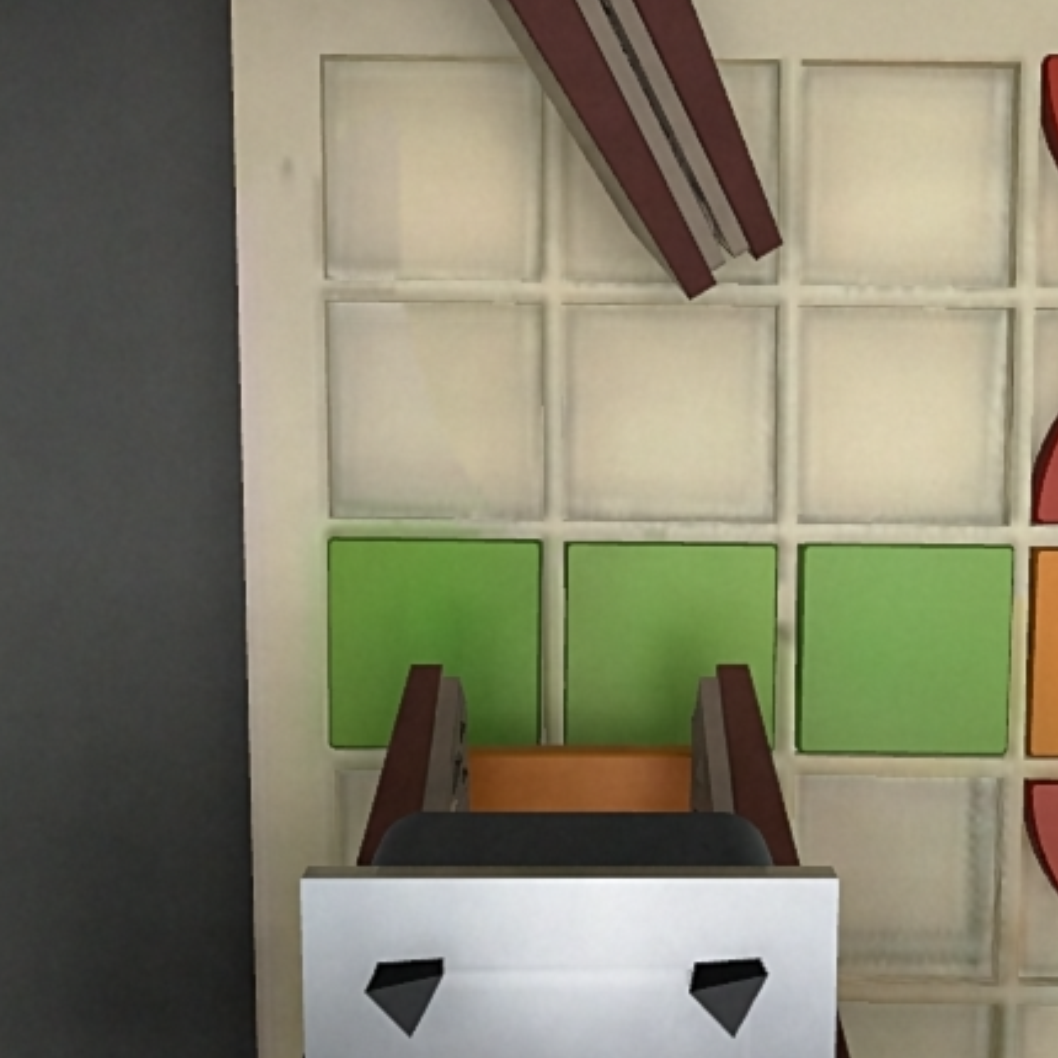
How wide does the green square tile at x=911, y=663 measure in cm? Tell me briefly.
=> Close to 2.6 centimetres.
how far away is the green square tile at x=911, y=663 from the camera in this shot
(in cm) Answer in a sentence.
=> The camera is 19.1 centimetres from the green square tile at x=911, y=663.
